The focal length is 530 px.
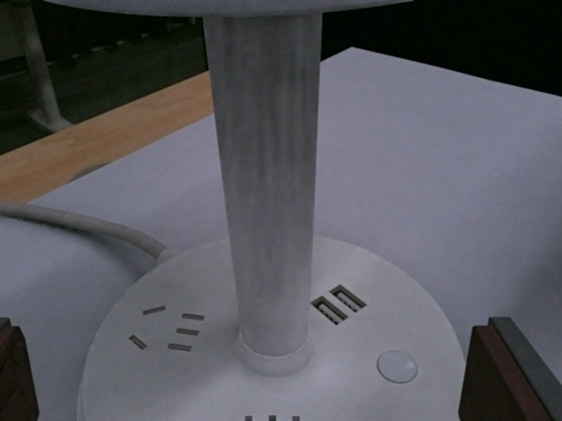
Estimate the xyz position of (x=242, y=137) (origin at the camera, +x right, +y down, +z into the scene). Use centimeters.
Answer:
(-0.8, -1.5, 10.9)

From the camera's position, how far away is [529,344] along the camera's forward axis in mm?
80

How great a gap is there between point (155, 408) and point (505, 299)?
5.80 inches

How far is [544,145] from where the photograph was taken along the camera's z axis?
1.064 ft

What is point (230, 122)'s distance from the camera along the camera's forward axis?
108mm

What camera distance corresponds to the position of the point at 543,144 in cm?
32.6

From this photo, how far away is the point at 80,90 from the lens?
6.121 ft

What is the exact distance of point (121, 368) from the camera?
15.7cm

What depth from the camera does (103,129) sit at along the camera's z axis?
1.299 feet

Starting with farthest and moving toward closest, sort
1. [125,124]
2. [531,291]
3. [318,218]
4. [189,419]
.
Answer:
[125,124] > [318,218] > [531,291] > [189,419]

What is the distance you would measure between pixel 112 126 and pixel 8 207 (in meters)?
0.15

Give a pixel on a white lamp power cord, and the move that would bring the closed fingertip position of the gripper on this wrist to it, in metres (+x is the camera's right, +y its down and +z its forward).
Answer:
[145, 242], offset (-0.051, -0.014, 0.132)

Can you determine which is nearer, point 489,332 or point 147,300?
point 489,332

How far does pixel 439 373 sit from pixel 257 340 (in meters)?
0.05

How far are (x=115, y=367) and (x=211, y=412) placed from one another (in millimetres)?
33

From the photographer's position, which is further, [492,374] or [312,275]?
[312,275]

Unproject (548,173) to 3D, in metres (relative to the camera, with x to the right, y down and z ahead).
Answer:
(0.149, -0.021, 0.298)

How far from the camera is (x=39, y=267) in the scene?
9.35 inches
